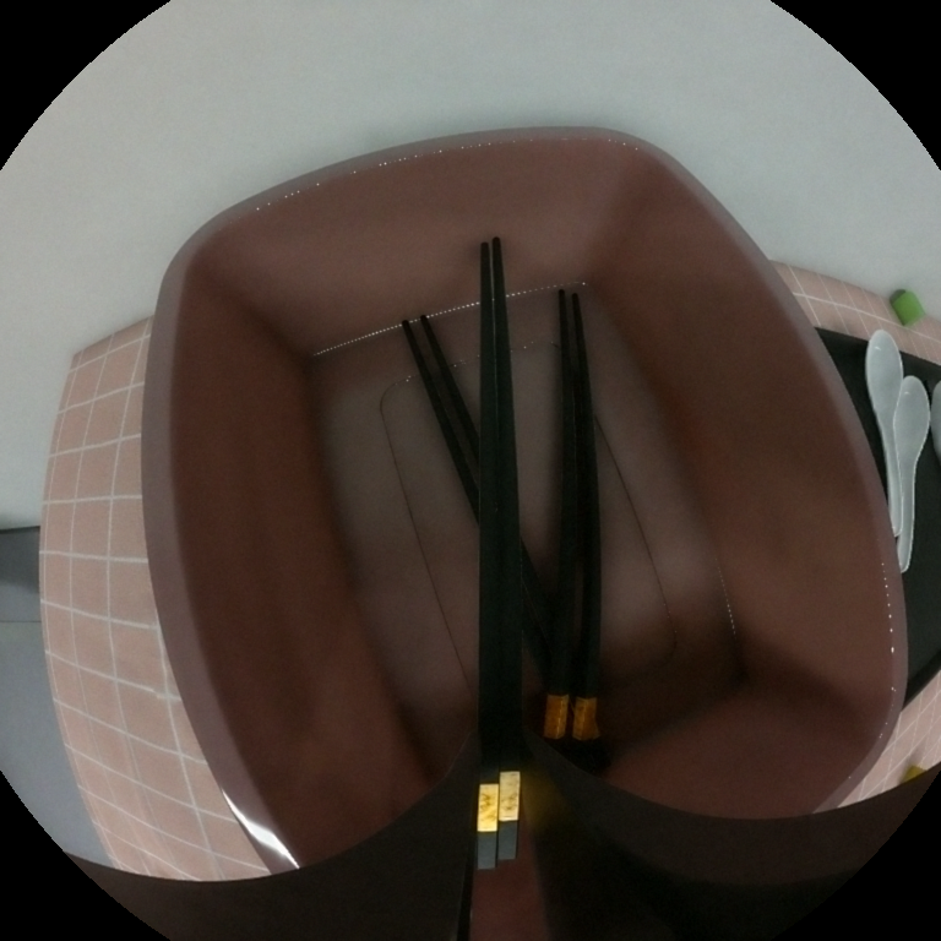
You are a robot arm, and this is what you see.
<question>Would the gripper have to move left or right to meet the point at (420, 634)?</question>
<answer>left</answer>
<question>Would the gripper have to move left or right to meet the white spoon at (885, 369)?</question>
<answer>right</answer>
<question>Would the gripper have to move left or right to meet the point at (444, 256)?</question>
<answer>left</answer>
<question>Would the gripper have to move left or right to meet the point at (615, 88)?</question>
<answer>right</answer>
<question>As the gripper's camera sees it, which way, up or down, to aim at the white spoon at (885, 369)?</question>
<answer>up</answer>
<question>With 270 mm more along my pointing direction, would I still be short of the white spoon at (885, 369)? (Y/N)</question>
<answer>N</answer>
